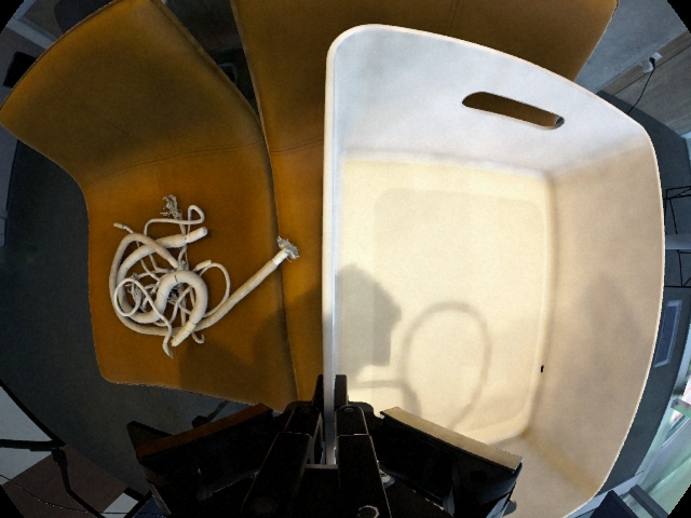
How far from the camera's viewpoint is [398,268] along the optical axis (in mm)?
274

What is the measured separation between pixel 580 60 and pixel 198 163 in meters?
0.522

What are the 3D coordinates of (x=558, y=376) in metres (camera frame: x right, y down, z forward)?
(0.261, 0.143, 0.258)

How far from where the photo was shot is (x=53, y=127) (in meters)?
0.216

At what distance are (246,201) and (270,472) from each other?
0.362 metres

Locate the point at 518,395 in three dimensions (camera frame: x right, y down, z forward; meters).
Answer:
(0.226, 0.178, 0.293)

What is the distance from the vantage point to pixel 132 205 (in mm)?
409

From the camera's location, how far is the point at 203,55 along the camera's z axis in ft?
0.676

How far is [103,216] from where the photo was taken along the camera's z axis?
40.3 cm

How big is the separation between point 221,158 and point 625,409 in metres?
0.575

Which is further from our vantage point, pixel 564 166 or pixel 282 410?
pixel 282 410

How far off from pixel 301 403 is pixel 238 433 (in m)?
0.039

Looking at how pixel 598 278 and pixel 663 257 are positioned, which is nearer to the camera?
pixel 663 257

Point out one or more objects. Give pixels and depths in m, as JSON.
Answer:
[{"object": "beige rope", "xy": [127, 239], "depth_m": 0.383}, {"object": "thick white rope", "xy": [166, 283], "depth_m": 0.362}]

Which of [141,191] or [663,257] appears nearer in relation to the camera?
[663,257]

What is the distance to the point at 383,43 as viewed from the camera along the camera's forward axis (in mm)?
118

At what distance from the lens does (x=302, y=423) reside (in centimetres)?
9.5

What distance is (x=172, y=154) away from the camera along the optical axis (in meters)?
0.369
